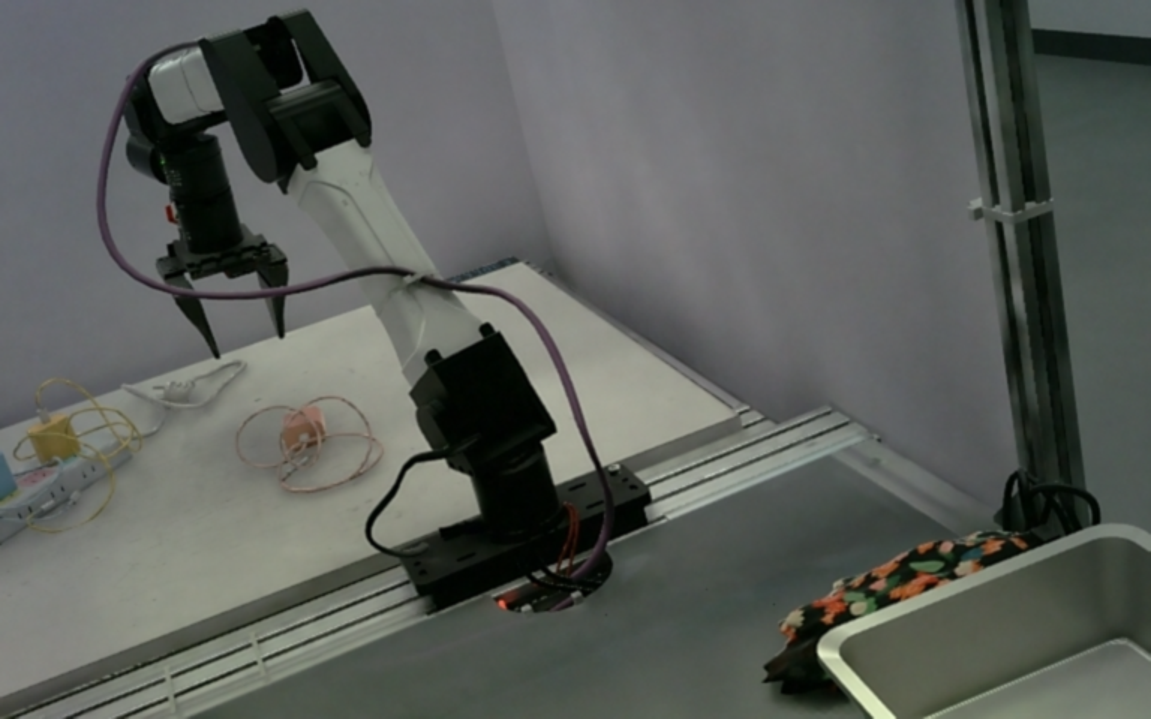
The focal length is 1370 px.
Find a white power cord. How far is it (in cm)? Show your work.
Location: (176, 396)
Endpoints: (151, 404), (247, 364)
Apparent size = sqrt((247 - 151)**2 + (404 - 364)**2) = 104 px
Real size ~ 12.5 cm
Depth = focal length * real size / apparent size = 1370 * 12.5 / 104 = 164.7 cm
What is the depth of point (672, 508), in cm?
111.1
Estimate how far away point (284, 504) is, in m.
1.30
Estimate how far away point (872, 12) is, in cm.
92.4
